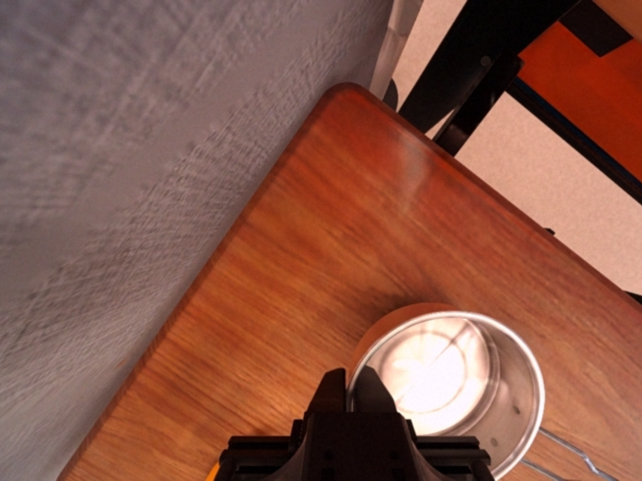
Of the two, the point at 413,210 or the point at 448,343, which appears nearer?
the point at 448,343

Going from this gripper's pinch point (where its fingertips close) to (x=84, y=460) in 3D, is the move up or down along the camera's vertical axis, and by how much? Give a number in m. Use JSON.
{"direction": "down", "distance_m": 0.088}

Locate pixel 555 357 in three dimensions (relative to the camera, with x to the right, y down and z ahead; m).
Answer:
(0.170, 0.085, 0.167)

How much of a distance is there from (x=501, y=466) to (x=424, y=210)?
5.62 inches

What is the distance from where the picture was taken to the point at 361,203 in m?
0.163

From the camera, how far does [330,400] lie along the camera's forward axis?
110 millimetres

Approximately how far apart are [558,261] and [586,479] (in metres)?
0.178

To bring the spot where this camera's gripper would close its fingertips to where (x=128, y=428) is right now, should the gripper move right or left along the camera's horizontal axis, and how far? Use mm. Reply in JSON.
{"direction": "left", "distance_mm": 159}

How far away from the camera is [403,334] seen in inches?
5.53

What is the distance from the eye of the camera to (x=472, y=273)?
164 millimetres

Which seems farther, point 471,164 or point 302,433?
point 471,164

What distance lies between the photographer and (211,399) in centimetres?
19.0

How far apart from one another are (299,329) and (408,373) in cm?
7.6

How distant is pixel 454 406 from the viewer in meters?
0.145

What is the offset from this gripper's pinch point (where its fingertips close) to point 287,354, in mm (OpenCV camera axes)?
(-39, 3, 41)

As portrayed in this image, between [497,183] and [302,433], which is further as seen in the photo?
[497,183]

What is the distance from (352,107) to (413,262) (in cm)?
10.9

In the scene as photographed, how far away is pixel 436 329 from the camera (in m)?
0.140

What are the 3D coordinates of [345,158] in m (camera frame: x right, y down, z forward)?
(0.018, -0.054, 0.161)

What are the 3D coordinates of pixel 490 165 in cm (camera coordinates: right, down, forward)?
(53.4, -23.4, 73.5)

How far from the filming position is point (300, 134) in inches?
6.47

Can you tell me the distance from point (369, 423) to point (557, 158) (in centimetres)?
102.0

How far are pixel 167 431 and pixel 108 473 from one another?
0.061 metres

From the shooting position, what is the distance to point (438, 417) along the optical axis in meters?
0.146

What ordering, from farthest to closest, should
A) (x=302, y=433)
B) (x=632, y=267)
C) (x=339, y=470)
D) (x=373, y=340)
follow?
(x=632, y=267) → (x=373, y=340) → (x=302, y=433) → (x=339, y=470)

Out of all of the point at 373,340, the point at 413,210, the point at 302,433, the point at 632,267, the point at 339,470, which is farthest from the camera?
the point at 632,267

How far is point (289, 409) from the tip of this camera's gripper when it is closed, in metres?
0.076
